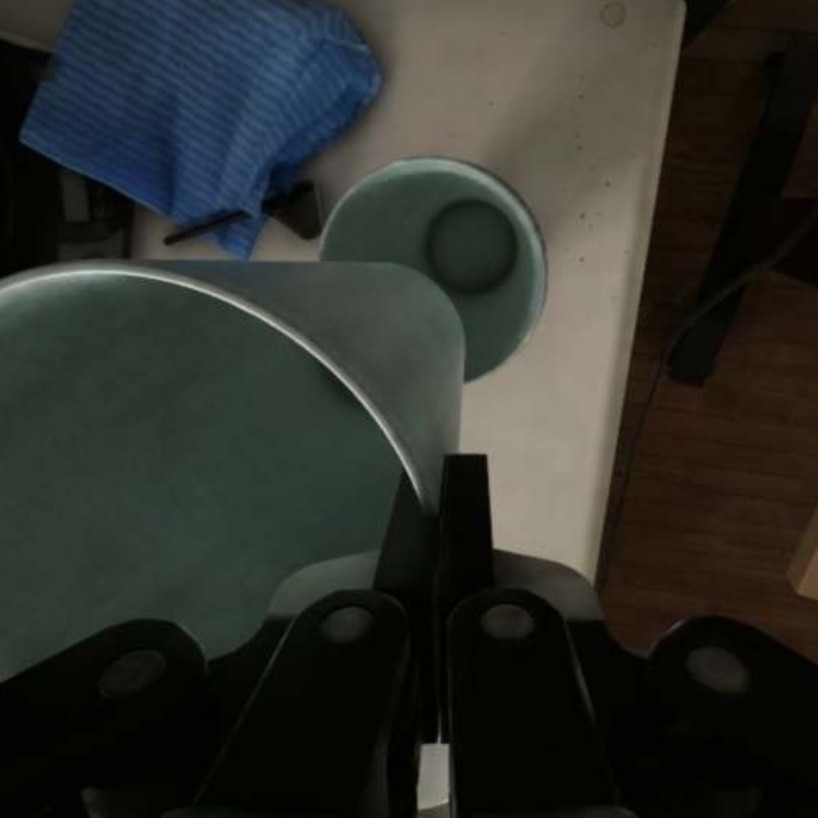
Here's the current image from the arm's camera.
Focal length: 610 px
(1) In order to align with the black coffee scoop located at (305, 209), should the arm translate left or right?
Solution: left
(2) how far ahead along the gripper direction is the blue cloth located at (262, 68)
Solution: 0.282 m
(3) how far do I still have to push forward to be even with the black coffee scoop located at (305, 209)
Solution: 0.267 m
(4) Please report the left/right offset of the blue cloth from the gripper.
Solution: left 0.116 m
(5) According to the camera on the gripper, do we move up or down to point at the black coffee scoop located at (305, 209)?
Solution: up
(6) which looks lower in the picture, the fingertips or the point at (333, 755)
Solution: the point at (333, 755)
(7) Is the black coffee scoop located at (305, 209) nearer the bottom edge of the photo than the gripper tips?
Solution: no
